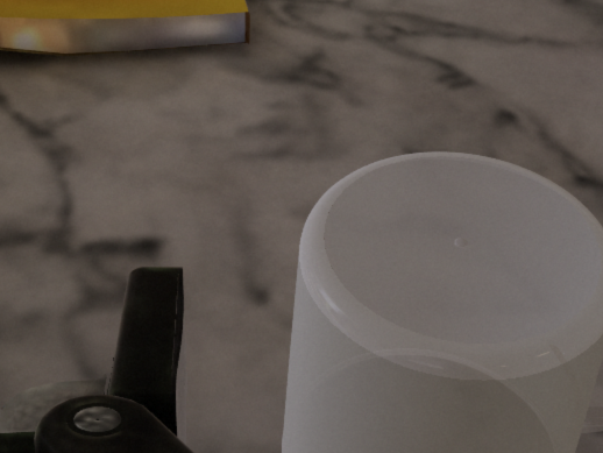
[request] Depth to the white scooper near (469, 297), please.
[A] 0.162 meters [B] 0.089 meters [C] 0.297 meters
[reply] A
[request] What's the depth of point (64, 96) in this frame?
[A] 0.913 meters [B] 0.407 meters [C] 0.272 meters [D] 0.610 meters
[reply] C
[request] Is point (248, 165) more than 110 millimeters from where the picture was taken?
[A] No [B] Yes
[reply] B
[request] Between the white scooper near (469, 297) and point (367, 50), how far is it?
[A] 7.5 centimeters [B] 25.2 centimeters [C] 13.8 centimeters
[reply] C
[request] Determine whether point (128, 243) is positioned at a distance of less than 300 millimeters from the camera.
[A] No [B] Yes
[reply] B
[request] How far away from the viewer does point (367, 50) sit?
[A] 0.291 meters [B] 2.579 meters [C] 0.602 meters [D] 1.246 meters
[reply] A
